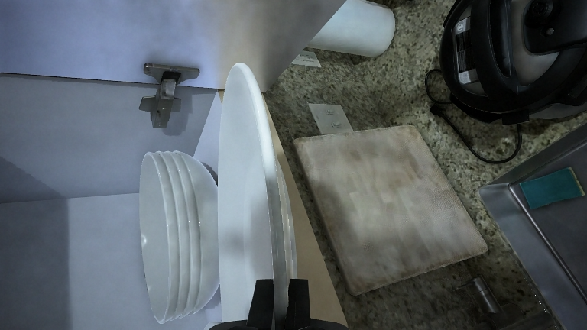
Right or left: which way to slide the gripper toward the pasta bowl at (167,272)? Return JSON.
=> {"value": "left"}
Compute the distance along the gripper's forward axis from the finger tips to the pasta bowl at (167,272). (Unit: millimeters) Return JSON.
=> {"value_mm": 380}
